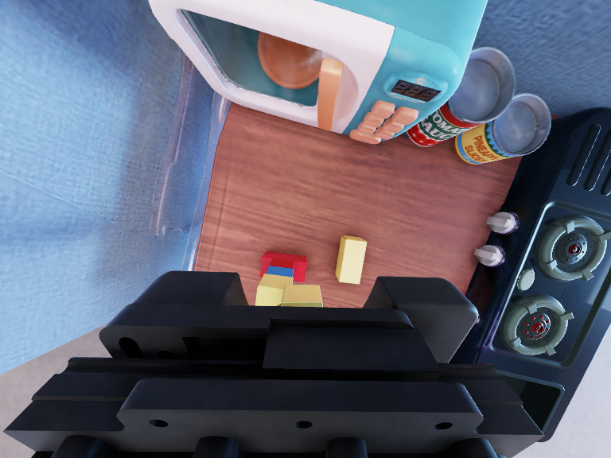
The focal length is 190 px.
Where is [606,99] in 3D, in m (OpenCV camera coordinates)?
(0.356, -0.153, 0.229)

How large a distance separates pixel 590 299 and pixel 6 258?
732 millimetres

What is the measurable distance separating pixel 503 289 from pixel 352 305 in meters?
0.199

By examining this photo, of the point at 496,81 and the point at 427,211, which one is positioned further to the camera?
the point at 427,211

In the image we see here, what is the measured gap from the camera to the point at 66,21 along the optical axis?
0.654ft

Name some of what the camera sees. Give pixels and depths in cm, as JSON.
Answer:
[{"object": "stove knob", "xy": [484, 257], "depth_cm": 27.3}, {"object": "yellow rectangular block", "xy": [356, 254], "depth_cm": 26.1}]

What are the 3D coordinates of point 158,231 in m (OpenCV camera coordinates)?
(-0.297, 0.006, 0.393)

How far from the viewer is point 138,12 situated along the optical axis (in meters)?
0.248

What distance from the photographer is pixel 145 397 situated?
26 mm

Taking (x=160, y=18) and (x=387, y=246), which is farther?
(x=387, y=246)

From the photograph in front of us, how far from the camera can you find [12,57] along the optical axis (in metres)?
0.182

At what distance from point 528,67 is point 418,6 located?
21.9cm

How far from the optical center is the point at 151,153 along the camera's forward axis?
330 mm

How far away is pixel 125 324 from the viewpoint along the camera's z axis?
0.035 metres

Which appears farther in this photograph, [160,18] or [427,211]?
[427,211]

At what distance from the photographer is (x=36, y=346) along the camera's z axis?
26.6cm

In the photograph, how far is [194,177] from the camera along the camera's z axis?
44.1 centimetres

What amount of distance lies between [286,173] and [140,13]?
0.275 meters
